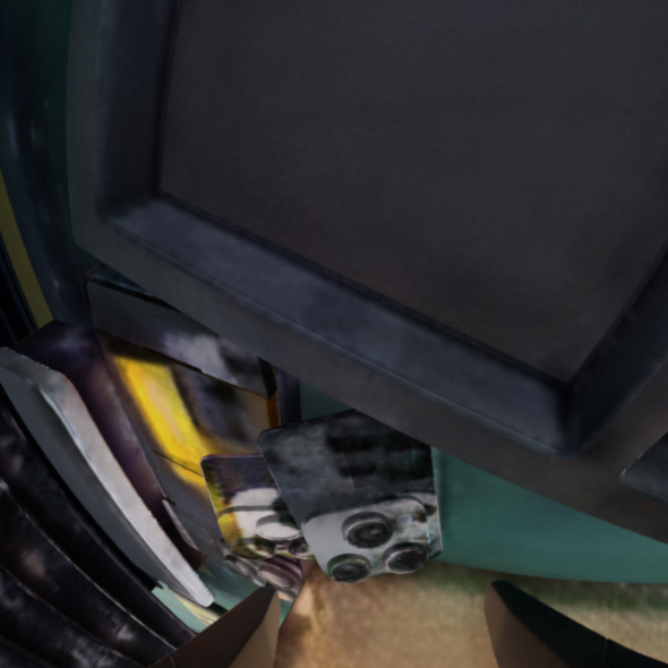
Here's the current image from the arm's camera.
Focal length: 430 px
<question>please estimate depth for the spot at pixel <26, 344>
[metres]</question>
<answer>0.135</answer>
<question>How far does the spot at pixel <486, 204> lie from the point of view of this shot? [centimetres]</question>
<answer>6.0</answer>
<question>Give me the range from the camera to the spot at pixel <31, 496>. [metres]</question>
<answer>0.101</answer>
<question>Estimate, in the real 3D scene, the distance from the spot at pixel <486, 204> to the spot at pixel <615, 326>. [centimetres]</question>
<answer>2.9</answer>
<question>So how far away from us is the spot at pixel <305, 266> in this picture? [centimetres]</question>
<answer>8.0</answer>
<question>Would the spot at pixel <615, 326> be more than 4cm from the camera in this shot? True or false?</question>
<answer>True.</answer>
